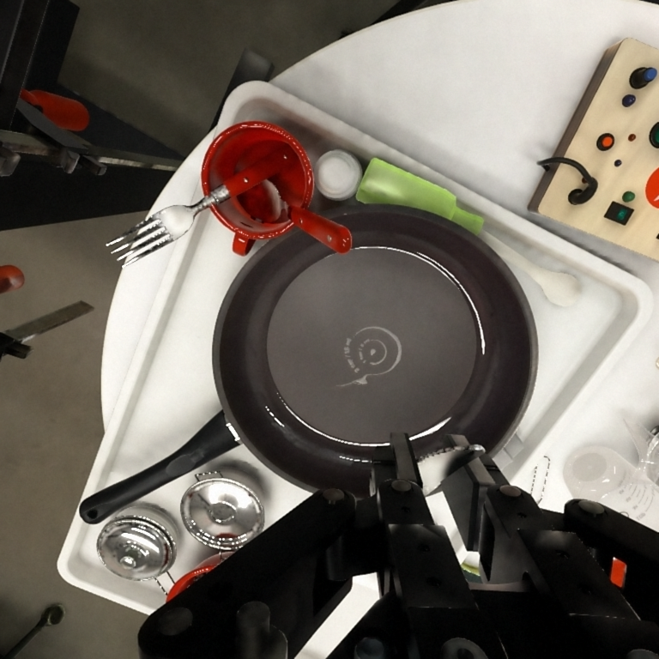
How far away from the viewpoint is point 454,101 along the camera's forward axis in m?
0.411

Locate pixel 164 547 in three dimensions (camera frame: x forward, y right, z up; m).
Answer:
(0.548, -0.202, -0.268)

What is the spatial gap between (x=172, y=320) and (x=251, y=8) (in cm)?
90.4

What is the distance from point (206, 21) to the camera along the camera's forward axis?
1.038 m

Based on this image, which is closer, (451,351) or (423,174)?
(423,174)

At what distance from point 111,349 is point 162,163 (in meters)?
0.221

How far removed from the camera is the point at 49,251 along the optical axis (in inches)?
48.50

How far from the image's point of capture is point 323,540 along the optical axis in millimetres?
101

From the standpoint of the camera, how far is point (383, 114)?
1.370ft

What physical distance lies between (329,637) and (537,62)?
0.727 meters

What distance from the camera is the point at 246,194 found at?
43.4cm

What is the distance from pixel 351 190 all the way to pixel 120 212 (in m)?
0.471

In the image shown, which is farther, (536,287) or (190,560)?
(190,560)

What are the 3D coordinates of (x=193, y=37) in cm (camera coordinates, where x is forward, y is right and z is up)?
(104.9, -31.9, 68.6)

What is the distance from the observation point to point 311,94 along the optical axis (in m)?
0.416

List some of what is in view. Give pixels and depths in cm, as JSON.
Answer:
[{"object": "knobbed steel lid", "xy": [123, 541], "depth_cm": 54.0}, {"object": "fork", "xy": [254, 174], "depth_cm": 39.1}, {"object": "beige spoon", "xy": [563, 293], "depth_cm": 45.2}, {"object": "whitish container", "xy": [340, 166], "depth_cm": 36.2}]

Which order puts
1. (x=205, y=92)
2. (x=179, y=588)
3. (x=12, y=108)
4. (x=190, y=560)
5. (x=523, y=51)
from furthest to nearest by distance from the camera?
1. (x=205, y=92)
2. (x=190, y=560)
3. (x=179, y=588)
4. (x=523, y=51)
5. (x=12, y=108)

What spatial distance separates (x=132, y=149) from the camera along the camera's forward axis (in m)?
1.012
